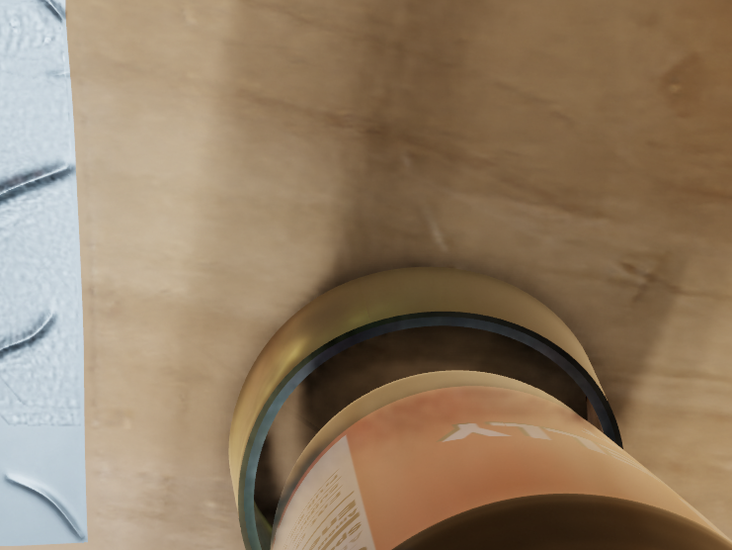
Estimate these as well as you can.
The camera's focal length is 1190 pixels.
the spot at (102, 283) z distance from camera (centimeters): 26.1
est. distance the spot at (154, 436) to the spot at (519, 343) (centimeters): 8.6
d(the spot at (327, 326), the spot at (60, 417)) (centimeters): 6.9
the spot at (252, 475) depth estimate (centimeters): 24.7
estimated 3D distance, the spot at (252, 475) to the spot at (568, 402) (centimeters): 7.8
